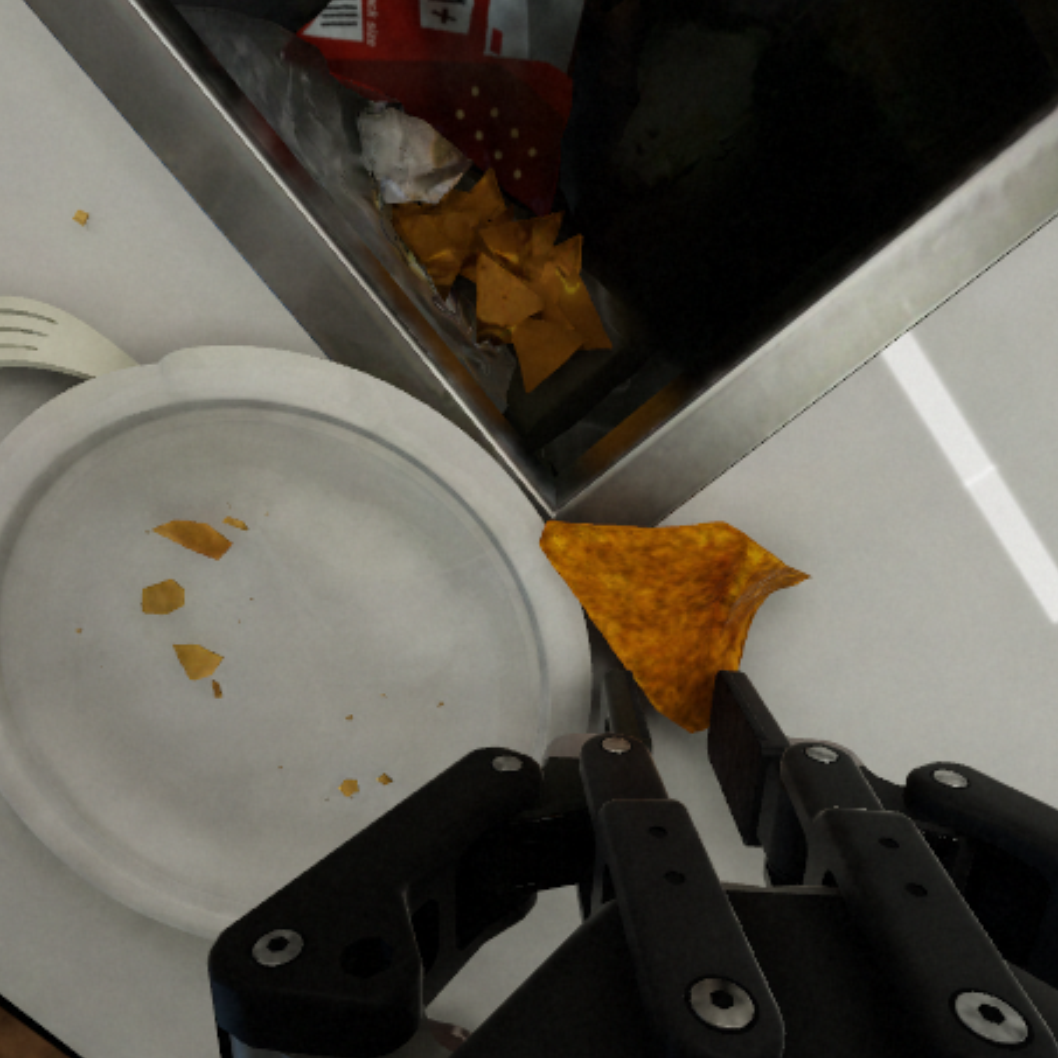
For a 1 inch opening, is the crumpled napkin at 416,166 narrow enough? no
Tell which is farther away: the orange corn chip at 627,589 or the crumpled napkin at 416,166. The crumpled napkin is the more distant one.
